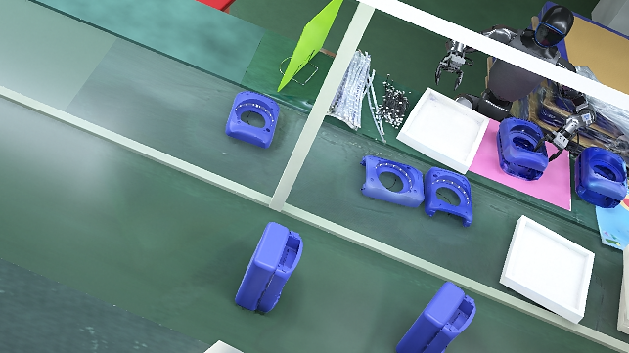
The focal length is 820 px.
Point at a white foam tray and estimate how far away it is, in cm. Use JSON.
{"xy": [446, 132], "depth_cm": 321.7}
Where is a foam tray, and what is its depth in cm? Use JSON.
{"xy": [542, 264], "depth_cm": 285.0}
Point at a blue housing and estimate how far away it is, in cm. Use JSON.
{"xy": [509, 133], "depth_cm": 321.2}
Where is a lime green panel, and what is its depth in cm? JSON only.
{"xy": [304, 51], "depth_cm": 313.5}
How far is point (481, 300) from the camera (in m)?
2.70
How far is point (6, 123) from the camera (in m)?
2.66
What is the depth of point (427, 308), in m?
2.32
